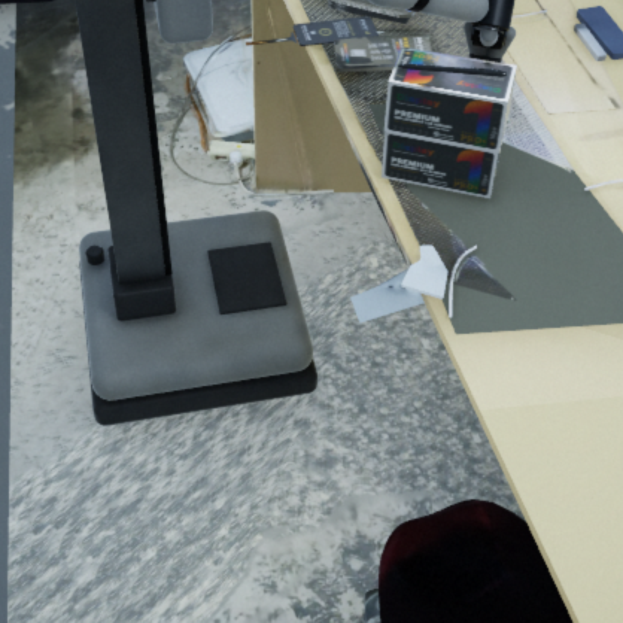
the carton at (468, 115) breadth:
19cm.
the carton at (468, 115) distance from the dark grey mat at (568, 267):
29cm.
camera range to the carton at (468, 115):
181cm.
